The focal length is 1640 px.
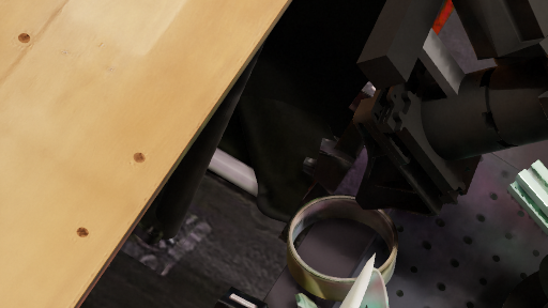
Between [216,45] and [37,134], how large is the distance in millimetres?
173

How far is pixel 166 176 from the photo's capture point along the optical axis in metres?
1.234

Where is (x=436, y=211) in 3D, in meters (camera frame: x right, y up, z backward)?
(0.115, -0.041, -1.163)

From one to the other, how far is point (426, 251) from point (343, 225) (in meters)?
0.067

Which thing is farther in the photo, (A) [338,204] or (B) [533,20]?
(A) [338,204]

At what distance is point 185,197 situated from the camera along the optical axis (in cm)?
211.3

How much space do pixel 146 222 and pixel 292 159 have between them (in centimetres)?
22.5

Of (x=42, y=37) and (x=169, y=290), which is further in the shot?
(x=169, y=290)

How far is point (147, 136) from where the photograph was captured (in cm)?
123.9

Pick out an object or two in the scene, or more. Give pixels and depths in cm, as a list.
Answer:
- ring (376, 218): 124.4 cm

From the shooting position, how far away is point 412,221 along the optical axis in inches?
49.91

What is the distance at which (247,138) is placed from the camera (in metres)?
2.249

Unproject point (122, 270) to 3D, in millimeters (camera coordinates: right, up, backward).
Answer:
(-199, -153, -2162)

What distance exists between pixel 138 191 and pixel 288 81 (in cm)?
104.9

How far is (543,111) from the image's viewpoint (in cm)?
106.9

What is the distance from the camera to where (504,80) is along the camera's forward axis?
1.089m

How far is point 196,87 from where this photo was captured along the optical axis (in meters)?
1.276
